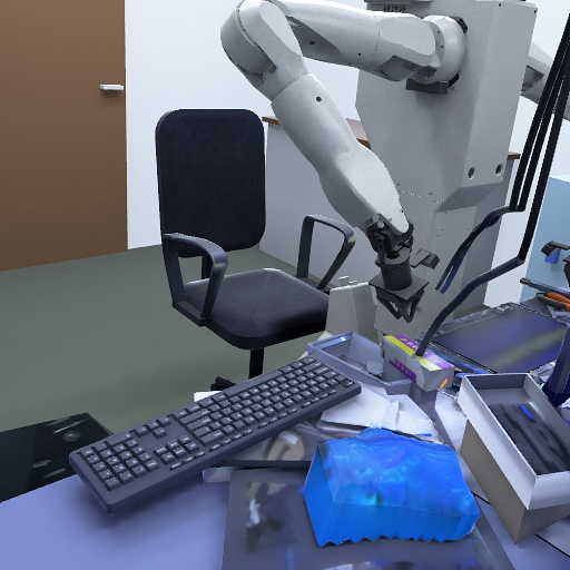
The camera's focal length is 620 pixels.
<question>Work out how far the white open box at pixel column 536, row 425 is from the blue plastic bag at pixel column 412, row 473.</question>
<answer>22.0 centimetres.</answer>
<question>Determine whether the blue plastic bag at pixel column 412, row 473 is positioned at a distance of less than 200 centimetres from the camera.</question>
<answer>Yep.</answer>
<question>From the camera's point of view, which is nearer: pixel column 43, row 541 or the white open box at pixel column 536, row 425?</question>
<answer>Pixel column 43, row 541.</answer>
